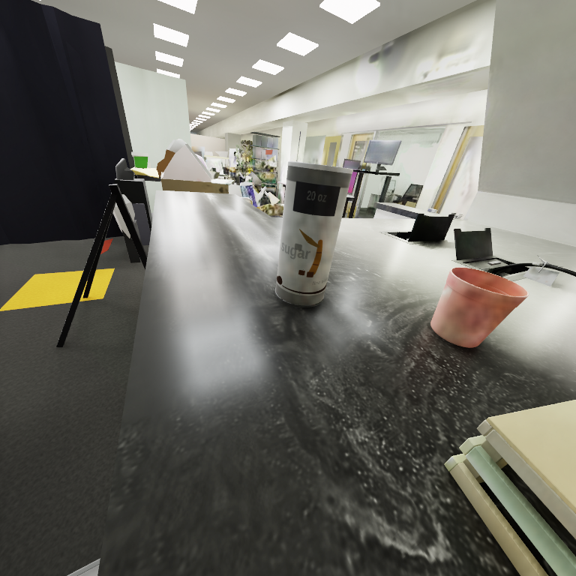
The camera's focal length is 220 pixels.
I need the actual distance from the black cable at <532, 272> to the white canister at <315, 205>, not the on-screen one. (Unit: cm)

64.1 cm.

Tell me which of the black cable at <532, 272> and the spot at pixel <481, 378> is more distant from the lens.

The black cable at <532, 272>.

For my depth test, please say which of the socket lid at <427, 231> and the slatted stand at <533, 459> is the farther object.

The socket lid.

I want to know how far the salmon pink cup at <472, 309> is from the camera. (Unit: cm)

24.9 cm.

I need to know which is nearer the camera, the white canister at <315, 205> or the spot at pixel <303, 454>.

The spot at pixel <303, 454>.

